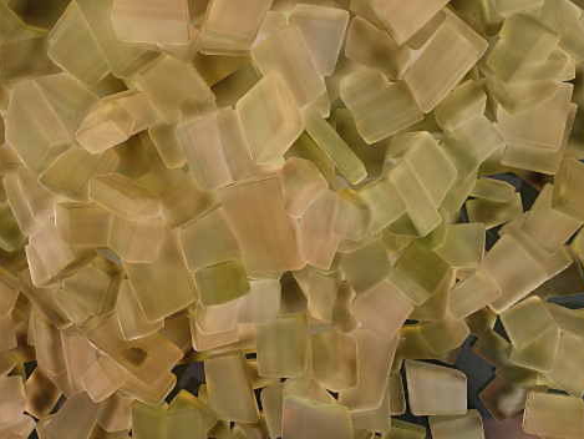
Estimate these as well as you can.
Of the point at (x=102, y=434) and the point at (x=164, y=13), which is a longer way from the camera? The point at (x=102, y=434)
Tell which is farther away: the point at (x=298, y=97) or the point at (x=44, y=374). The point at (x=44, y=374)
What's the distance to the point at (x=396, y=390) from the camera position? 16 cm
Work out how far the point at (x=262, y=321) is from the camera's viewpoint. 15 cm
